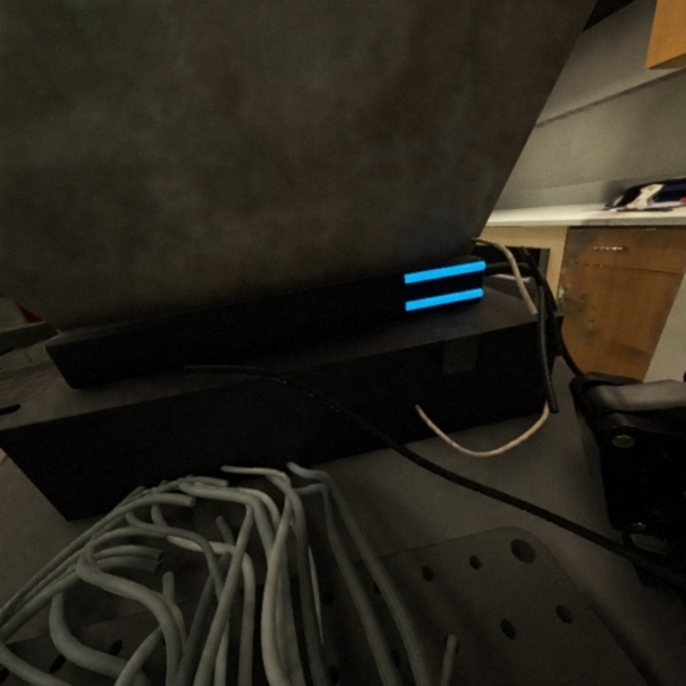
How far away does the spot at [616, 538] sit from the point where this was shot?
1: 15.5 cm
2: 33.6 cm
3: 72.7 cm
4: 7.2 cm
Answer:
1
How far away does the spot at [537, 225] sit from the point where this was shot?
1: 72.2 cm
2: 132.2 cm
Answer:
2
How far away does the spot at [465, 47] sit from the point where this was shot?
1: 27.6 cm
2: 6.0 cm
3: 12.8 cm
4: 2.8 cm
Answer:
3
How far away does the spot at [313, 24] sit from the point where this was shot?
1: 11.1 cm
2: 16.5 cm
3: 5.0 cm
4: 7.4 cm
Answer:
1
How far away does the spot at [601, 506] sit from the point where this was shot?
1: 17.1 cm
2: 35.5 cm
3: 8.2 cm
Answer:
1
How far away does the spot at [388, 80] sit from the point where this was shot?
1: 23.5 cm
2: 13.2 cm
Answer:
2
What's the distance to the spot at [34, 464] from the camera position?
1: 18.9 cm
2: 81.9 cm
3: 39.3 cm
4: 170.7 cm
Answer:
1
